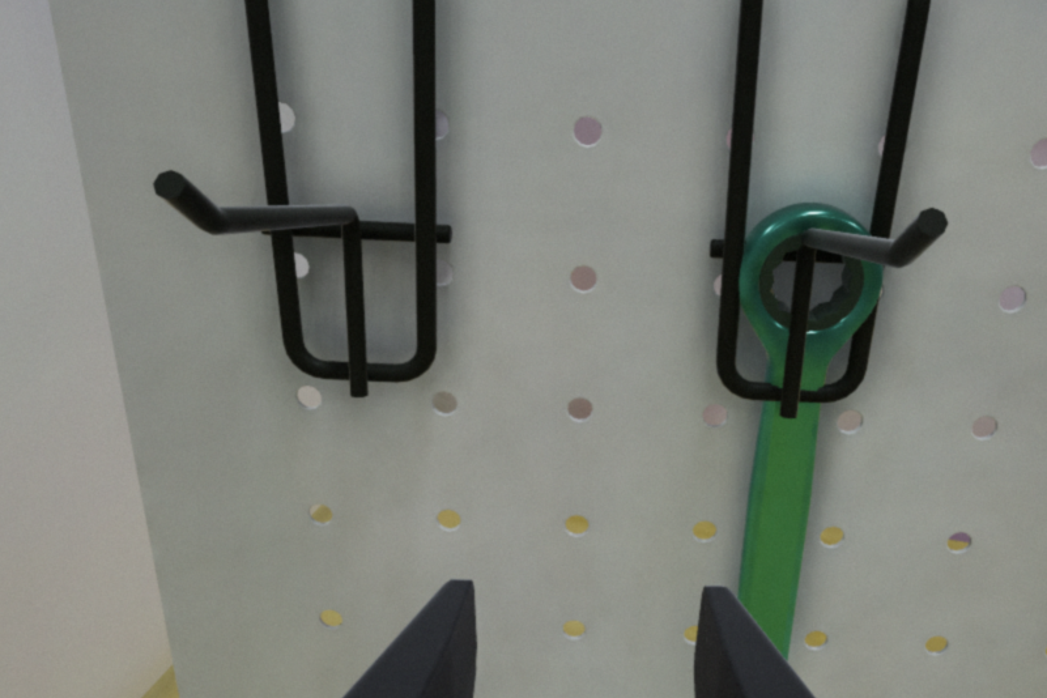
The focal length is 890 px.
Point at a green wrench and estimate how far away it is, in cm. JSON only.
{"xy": [773, 515], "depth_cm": 17.2}
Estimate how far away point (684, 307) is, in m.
0.162
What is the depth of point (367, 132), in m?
0.150
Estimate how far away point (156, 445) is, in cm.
17.4
